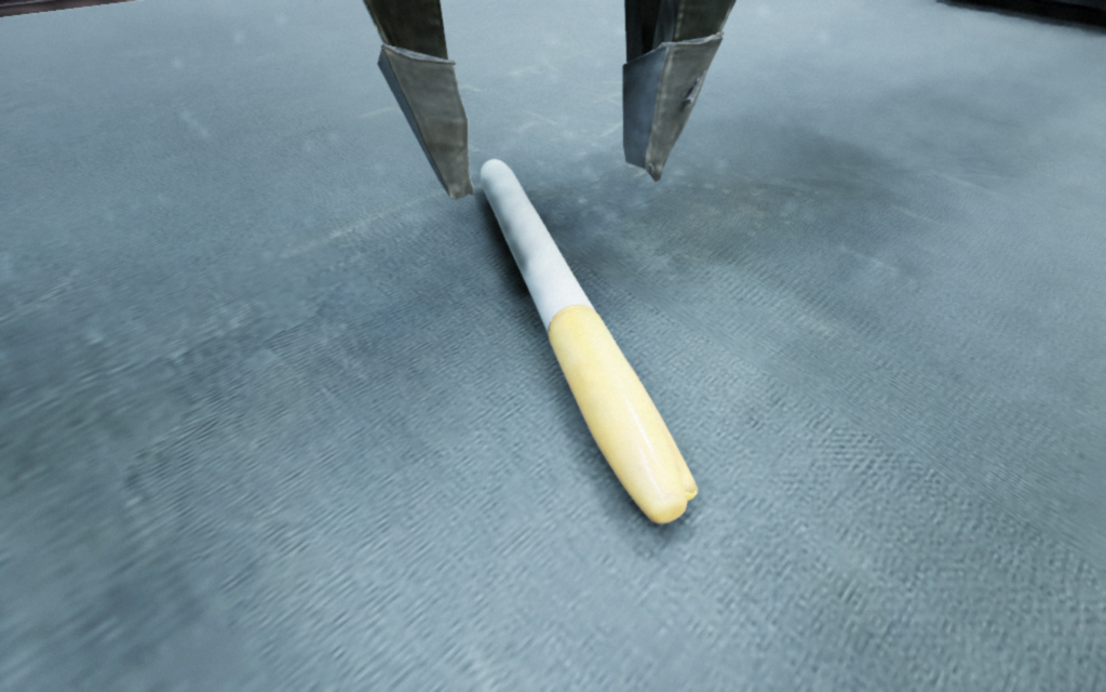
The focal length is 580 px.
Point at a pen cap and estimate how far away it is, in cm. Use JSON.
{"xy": [620, 407], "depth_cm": 10.9}
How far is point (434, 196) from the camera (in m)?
0.19
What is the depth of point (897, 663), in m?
0.09
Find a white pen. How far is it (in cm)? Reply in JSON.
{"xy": [560, 293], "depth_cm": 13.5}
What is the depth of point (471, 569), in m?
0.10
